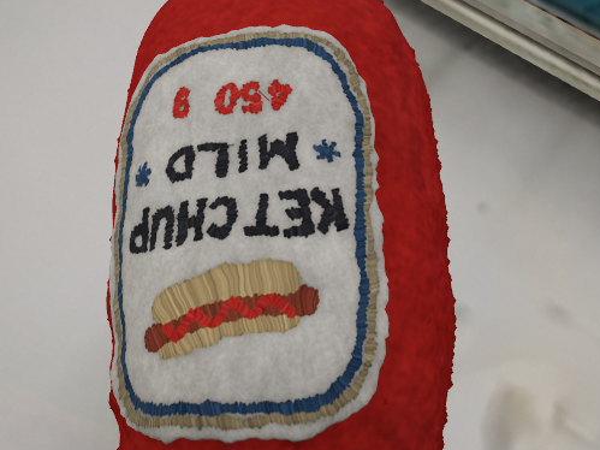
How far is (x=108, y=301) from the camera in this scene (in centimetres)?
14.5

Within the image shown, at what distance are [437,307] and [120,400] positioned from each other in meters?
0.06

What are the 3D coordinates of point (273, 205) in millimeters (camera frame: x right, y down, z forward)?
(-5, -4, 124)

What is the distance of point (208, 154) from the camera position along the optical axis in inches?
5.14

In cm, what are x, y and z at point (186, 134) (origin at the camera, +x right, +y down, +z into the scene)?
(-2.2, -1.7, 13.4)

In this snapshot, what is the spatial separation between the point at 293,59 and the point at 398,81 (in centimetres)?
2.5

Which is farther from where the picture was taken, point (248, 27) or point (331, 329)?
point (248, 27)

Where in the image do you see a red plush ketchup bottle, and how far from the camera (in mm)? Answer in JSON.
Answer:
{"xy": [269, 207], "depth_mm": 123}

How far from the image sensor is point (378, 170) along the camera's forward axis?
0.439 feet

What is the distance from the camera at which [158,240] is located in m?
0.13

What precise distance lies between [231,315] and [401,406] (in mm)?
33

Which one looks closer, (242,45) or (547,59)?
(242,45)

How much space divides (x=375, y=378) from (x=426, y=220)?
1.46 inches

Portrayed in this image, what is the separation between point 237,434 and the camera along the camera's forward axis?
0.11 meters

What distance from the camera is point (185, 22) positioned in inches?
5.80

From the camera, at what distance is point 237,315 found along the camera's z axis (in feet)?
0.39

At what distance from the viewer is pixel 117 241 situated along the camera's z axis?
14.0cm

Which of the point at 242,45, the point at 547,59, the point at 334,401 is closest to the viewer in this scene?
the point at 334,401
